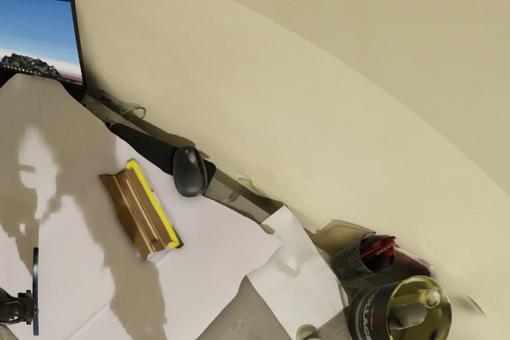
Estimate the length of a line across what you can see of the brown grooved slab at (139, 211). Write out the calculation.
Actual span ≈ 7.6 cm
Edge pixels: (120, 222), (158, 201)
Span in pixels = √((158 - 120)² + (222 - 201)²) = 43 px
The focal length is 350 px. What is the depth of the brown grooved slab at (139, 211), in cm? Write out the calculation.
Distance from the camera = focal length × actual span / span in pixels = 350 × 7.6 / 43 = 61.9 cm
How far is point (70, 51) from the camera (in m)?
0.59
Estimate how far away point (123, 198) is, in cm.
60.2
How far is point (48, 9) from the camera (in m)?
0.51
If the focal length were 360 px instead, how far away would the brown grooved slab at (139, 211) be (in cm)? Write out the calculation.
Distance from the camera = focal length × actual span / span in pixels = 360 × 7.6 / 43 = 63.6 cm
